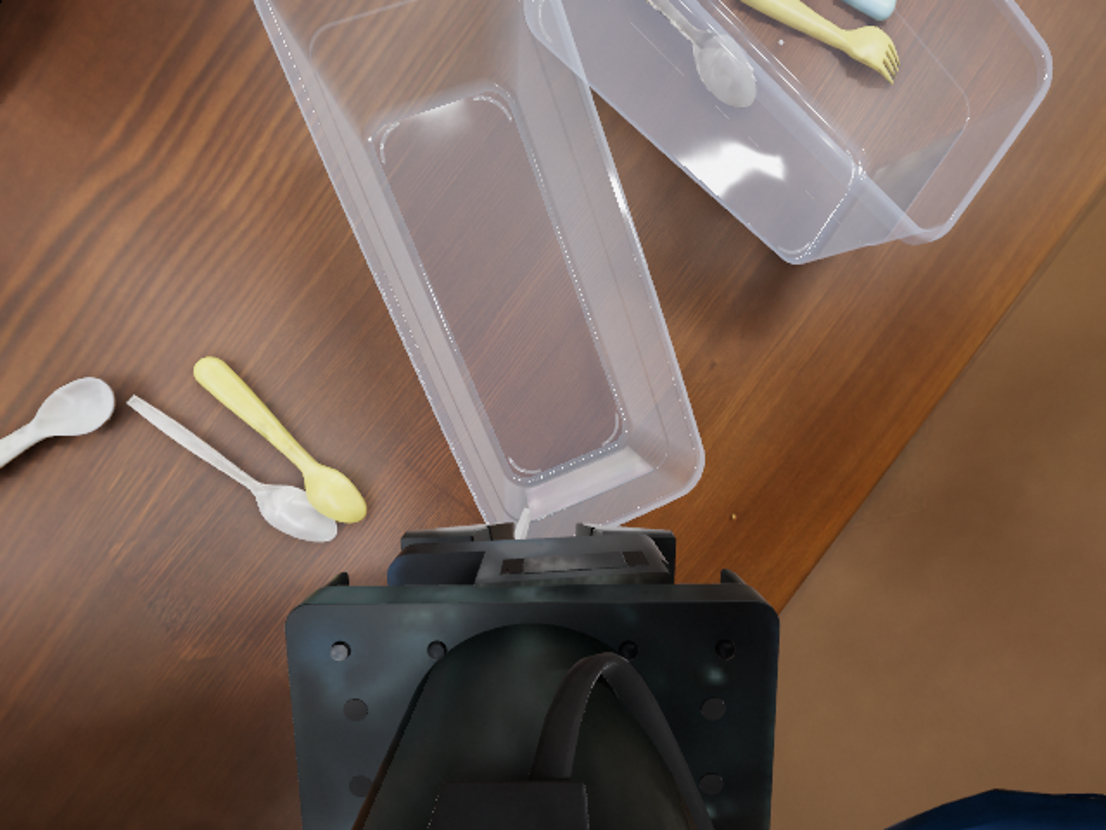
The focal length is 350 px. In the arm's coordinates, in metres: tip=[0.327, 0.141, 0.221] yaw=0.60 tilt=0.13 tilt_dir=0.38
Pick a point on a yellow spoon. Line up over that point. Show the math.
Yellow spoon: at (325, 498)
Where the gripper would land: (529, 468)
Offset right in the picture ≈ -0.154 m
Offset up in the picture ≈ -0.015 m
Picture right, in the arm's axes = (cos(yaw), sin(yaw)) = (cos(0.60), sin(0.60)) = (0.825, 0.565)
Picture up, in the arm's axes = (-sin(yaw), cos(yaw)) = (-0.565, 0.825)
Move = offset right × picture right + offset up × picture up = -0.154 × (0.825, 0.565) + (-0.015) × (-0.565, 0.825) = (-0.119, -0.099) m
Target = tip + move = (0.327, 0.141) + (-0.119, -0.099) = (0.208, 0.042) m
Distance to move = √((-0.119)² + (-0.099)²) = 0.155 m
Lined up already (within 0.02 m)? 0.155 ≥ 0.02, so no
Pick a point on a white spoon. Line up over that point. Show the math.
White spoon: at (82, 408)
Where the gripper would land: (529, 468)
Offset right in the picture ≈ -0.314 m
Offset up in the picture ≈ 0.054 m
Picture right, in the arm's axes = (cos(yaw), sin(yaw)) = (cos(0.60), sin(0.60)) = (0.825, 0.565)
Picture up, in the arm's axes = (-sin(yaw), cos(yaw)) = (-0.565, 0.825)
Move = offset right × picture right + offset up × picture up = -0.314 × (0.825, 0.565) + 0.054 × (-0.565, 0.825) = (-0.290, -0.133) m
Target = tip + move = (0.327, 0.141) + (-0.290, -0.133) = (0.037, 0.008) m
Distance to move = √((-0.290)² + (-0.133)²) = 0.319 m
Lined up already (within 0.02 m)? 0.319 ≥ 0.02, so no
